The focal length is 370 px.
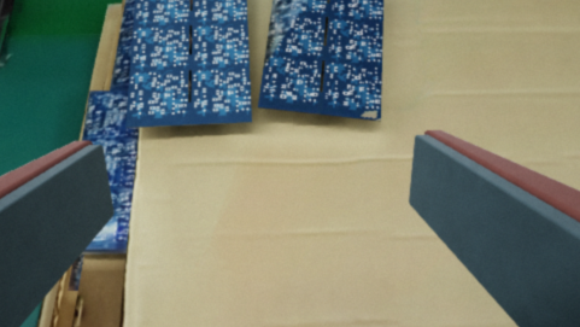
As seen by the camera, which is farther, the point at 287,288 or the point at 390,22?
the point at 390,22

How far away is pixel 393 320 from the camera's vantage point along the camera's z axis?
269mm

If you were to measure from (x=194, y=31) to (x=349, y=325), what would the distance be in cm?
25.8

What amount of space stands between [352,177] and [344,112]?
0.052m

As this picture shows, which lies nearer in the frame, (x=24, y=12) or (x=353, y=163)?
(x=353, y=163)

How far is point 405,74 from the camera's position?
33.0cm

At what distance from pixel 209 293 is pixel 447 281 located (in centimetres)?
17.4

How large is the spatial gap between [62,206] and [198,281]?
0.694 ft

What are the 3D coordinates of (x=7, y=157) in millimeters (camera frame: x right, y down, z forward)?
(-298, -6, 387)

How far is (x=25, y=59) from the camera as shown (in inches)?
16.63

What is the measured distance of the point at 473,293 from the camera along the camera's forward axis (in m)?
0.277

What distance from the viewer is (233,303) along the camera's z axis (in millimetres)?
266

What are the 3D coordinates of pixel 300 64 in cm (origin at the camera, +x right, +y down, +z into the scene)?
(0.9, -8.0, 30.0)

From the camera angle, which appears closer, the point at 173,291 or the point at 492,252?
the point at 492,252

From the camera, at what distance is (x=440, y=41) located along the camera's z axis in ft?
1.122

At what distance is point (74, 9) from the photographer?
44.7 cm

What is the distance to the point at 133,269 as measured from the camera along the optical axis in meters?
0.268
